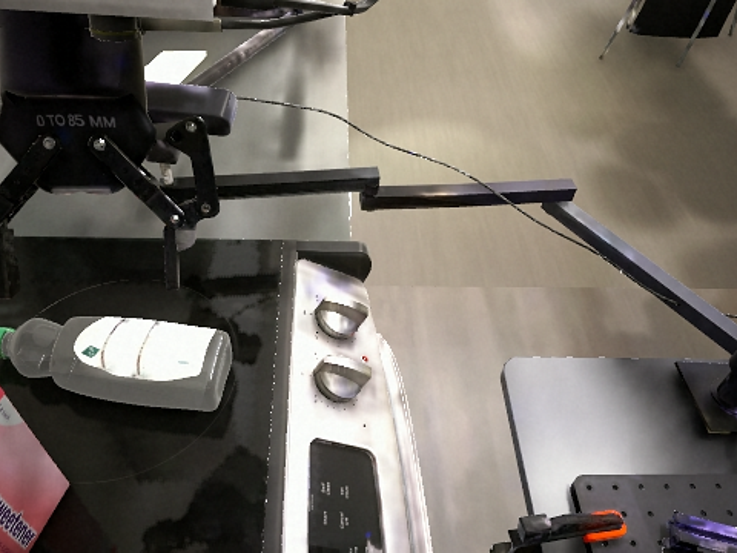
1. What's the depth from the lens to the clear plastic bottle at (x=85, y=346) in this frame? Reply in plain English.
Somewhere near 21.5 inches.
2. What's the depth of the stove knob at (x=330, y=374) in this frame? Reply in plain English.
Somewhere near 23.6 inches.
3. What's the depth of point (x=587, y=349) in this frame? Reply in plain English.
Somewhere near 71.3 inches.
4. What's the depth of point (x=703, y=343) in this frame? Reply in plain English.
Somewhere near 73.2 inches.
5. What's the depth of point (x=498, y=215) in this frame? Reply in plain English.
Somewhere near 86.4 inches.
